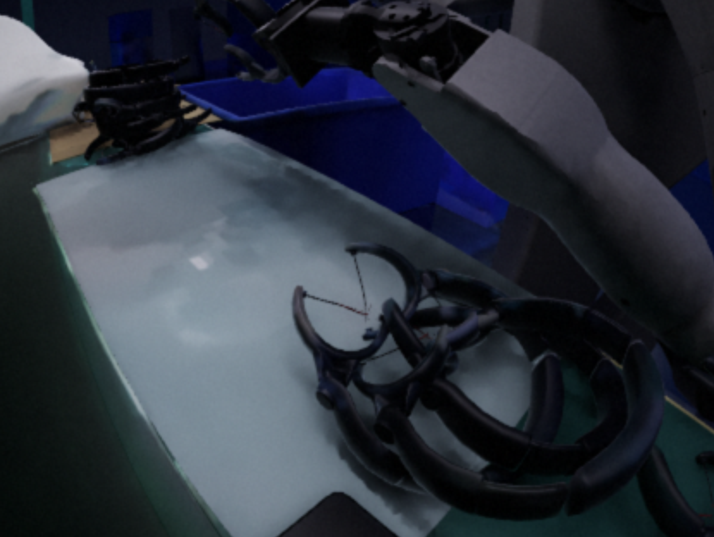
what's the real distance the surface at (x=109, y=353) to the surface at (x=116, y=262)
0.130m
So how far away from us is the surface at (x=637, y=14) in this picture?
0.386m
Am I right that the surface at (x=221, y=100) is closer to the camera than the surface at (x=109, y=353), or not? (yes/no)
no
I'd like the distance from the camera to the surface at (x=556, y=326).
0.268m
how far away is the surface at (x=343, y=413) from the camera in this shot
0.218m
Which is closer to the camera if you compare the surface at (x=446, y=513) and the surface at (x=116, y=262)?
the surface at (x=446, y=513)
